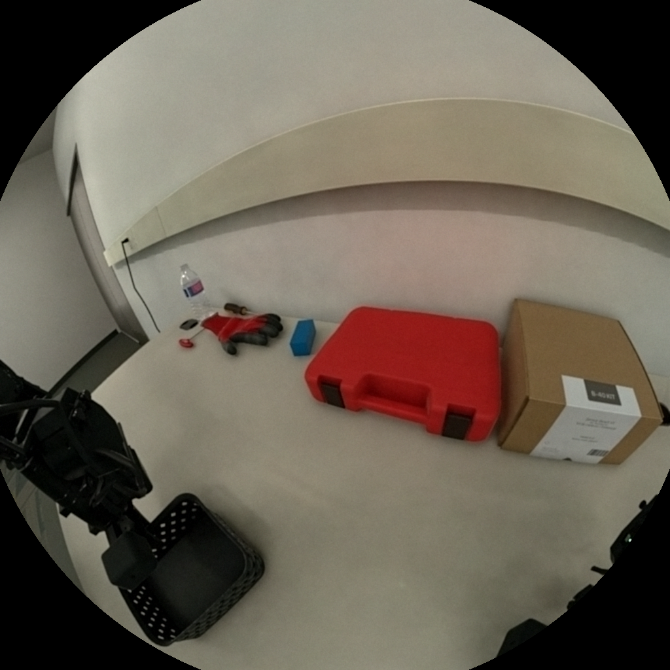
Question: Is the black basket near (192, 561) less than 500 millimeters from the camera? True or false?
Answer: True.

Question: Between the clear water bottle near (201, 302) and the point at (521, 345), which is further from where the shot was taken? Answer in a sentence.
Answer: Ranking the point at (521, 345) and the clear water bottle near (201, 302) by depth, the farther comes out as the clear water bottle near (201, 302).

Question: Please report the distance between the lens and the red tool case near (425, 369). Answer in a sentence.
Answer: The distance from the camera to the red tool case near (425, 369) is 320 millimeters.

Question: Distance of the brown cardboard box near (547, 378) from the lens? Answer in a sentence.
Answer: The z-distance from the camera to the brown cardboard box near (547, 378) is 206 millimeters.

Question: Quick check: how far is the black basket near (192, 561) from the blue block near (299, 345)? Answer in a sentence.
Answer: Going straight from the black basket near (192, 561) to the blue block near (299, 345) covers 424 millimeters.

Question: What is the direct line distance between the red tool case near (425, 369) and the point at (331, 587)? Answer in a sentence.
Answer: A string stretched from the red tool case near (425, 369) to the point at (331, 587) would measure 300 millimeters.

